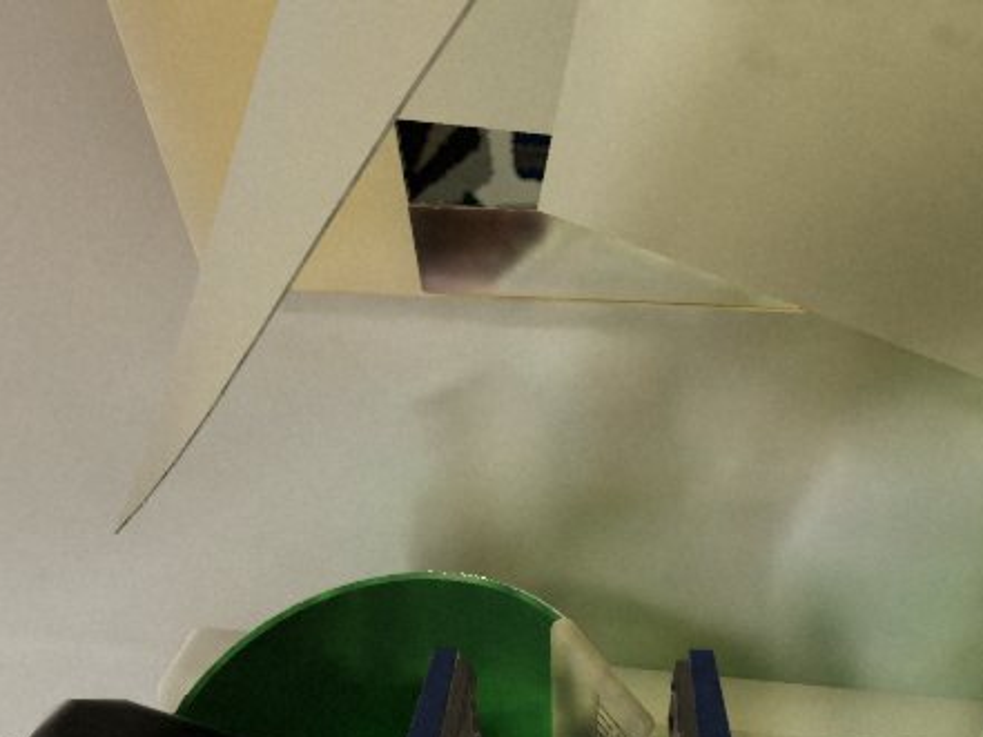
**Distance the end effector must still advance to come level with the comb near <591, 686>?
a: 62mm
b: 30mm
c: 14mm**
c

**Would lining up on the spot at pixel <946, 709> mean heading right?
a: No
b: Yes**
b

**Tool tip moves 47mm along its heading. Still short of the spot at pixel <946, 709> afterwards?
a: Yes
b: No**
a

